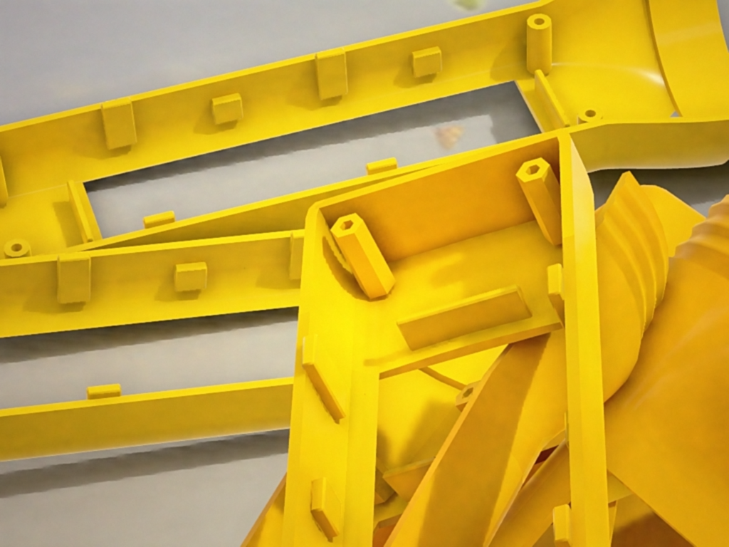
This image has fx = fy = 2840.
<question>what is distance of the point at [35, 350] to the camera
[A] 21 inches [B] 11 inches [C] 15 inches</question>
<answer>A</answer>
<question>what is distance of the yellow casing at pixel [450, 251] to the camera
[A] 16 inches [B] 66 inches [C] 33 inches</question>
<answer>A</answer>
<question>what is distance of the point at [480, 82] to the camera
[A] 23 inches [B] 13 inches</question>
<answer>A</answer>
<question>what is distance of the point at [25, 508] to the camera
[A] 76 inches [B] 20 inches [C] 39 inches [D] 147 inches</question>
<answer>B</answer>
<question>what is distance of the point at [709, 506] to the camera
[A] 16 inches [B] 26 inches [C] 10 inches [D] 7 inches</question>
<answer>A</answer>
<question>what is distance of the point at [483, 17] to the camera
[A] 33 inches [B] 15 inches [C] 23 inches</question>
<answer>C</answer>
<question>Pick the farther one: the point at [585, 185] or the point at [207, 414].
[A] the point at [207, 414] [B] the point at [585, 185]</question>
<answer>A</answer>
